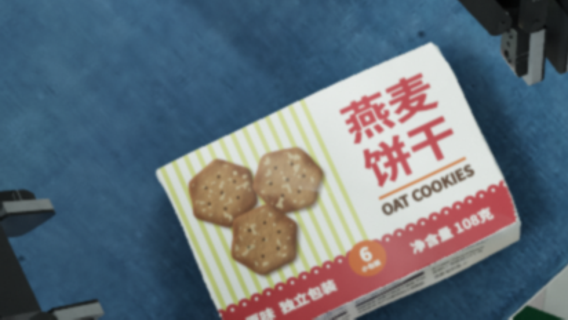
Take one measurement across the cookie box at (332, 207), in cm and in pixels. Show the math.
Physical size ≈ 15.1 cm
Endpoints: (198, 268), (485, 138)
Size in pixels = √((485 - 198)² + (268 - 138)²) = 315 px
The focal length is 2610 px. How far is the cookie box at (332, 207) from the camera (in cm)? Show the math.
Distance = focal length · physical size / size in pixels = 2610 · 15.1 / 315 = 125.1 cm
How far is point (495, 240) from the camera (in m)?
1.279
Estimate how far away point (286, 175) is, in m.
1.258
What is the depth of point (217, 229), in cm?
124.8
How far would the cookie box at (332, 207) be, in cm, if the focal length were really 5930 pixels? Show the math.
Distance = focal length · physical size / size in pixels = 5930 · 15.1 / 315 = 284.3 cm
